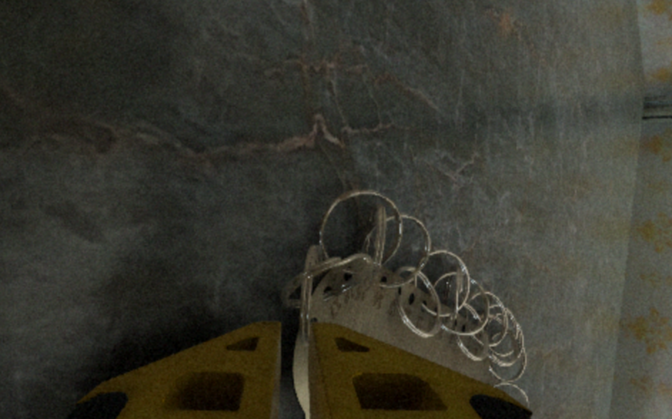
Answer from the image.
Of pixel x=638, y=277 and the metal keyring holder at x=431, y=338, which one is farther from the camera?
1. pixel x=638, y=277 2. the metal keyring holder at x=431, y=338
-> 1. pixel x=638, y=277
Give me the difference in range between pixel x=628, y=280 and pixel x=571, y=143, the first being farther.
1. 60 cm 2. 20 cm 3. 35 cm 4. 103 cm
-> 3. 35 cm
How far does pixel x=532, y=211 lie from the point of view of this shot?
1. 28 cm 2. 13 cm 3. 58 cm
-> 1. 28 cm
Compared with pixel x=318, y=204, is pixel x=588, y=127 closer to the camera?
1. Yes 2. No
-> 2. No
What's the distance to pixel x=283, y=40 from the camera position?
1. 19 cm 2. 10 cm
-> 2. 10 cm
